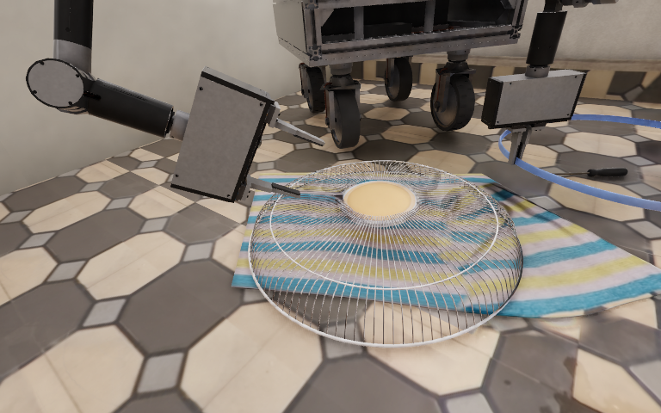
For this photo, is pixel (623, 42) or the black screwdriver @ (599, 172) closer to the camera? The black screwdriver @ (599, 172).
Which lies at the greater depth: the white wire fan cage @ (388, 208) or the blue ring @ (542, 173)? The blue ring.
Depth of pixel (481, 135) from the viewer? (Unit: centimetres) Approx. 89.8cm.
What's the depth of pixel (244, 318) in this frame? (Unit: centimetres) Approx. 42.2cm.
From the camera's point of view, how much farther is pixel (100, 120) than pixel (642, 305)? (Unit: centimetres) Approx. 49.4cm.
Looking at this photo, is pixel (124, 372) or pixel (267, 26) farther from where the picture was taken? Pixel (267, 26).
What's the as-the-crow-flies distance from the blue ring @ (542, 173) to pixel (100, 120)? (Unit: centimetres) Approx. 110.7cm.
